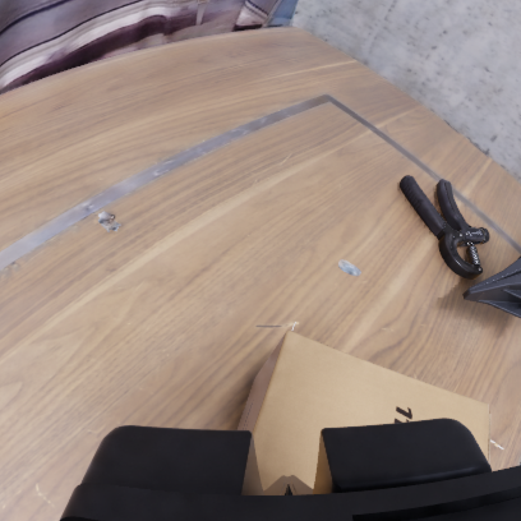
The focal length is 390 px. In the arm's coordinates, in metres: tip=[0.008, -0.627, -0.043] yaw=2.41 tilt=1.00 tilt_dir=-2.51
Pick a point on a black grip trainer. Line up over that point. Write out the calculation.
Black grip trainer: pixel (455, 231)
Where the gripper would land: (266, 489)
Error right in the picture ≈ 0.254 m
Error up in the picture ≈ 0.282 m
Picture right, in the arm's axes = (cos(yaw), sin(yaw)) = (cos(2.41), sin(2.41)) = (-0.744, 0.668)
Picture up, in the arm's axes = (-sin(yaw), cos(yaw)) = (-0.668, -0.744)
Move = error right × picture right + error up × picture up = 0.254 × (-0.744, 0.668) + 0.282 × (-0.668, -0.744) = (-0.377, -0.040) m
Target = tip + move = (0.008, -0.627) + (-0.377, -0.040) = (-0.369, -0.667) m
Distance to move = √((-0.377)² + (-0.040)²) = 0.379 m
Lined up before moving (within 0.02 m)? 0.379 ≥ 0.02, so no
